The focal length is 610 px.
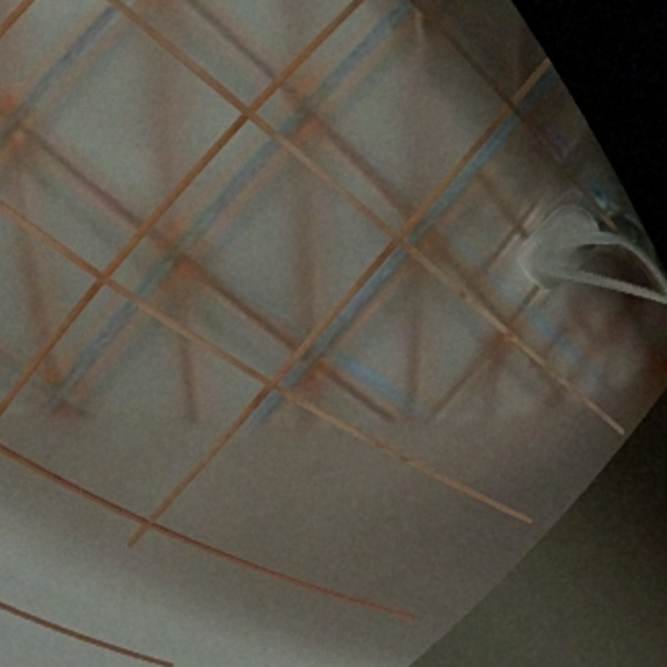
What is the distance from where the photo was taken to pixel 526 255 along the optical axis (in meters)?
0.365

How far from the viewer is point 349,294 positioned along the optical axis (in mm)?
319

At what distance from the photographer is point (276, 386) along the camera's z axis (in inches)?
12.70

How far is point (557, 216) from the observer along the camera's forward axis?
1.188ft

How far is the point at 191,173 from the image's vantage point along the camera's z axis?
0.261 metres

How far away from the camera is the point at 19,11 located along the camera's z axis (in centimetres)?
20.3

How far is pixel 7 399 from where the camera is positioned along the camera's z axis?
26.8 centimetres

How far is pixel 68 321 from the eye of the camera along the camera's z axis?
266 mm
